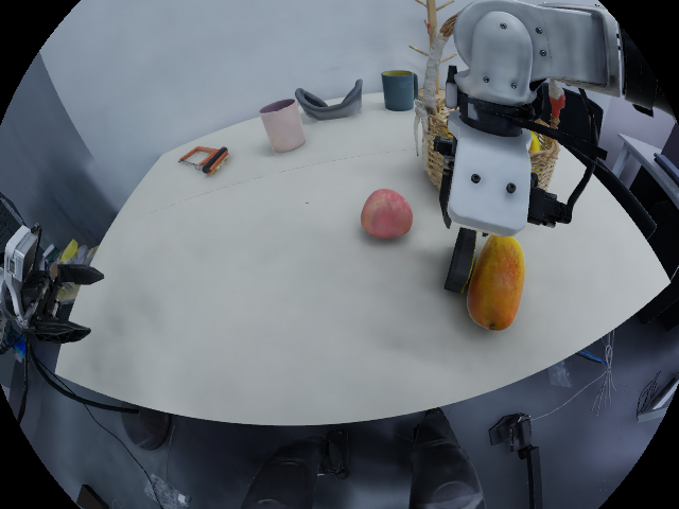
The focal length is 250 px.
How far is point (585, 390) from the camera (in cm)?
59.8
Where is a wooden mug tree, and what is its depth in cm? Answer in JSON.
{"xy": [431, 5], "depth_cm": 37.0}
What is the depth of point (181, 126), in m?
0.660
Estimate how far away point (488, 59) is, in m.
0.094
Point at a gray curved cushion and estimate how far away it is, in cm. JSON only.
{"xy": [344, 108], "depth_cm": 52.8}
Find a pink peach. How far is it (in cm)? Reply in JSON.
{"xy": [385, 218], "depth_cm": 26.6}
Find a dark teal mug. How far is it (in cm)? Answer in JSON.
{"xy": [400, 97], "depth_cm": 50.6}
